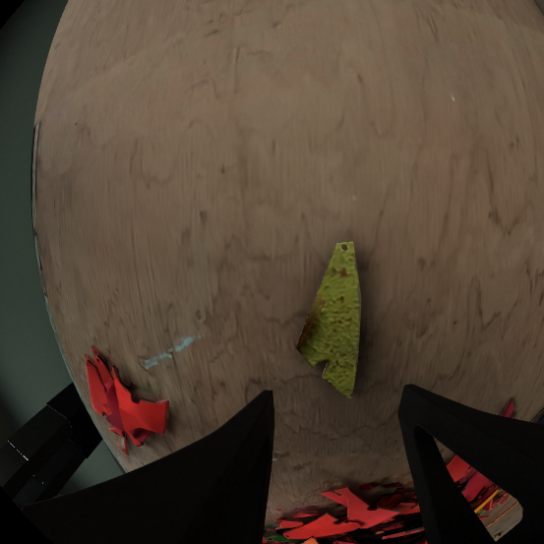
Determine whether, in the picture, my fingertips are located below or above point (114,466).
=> Above.
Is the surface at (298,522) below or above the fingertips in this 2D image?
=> Below.
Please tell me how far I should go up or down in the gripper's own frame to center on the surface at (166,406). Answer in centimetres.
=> 5.0 cm down.
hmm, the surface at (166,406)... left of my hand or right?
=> Left.
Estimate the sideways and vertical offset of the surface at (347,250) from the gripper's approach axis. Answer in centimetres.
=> 0.6 cm right, 4.5 cm up.
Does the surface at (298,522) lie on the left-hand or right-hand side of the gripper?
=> Left.
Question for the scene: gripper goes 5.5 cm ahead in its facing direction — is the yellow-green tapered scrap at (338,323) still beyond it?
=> No.
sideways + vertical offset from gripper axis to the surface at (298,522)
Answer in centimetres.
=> 1.7 cm left, 18.1 cm down.
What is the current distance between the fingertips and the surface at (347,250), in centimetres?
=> 6.1 cm.
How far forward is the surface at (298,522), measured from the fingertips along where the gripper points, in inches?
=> 1.2 in.
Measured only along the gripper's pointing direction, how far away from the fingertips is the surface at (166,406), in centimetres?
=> 4.1 cm.
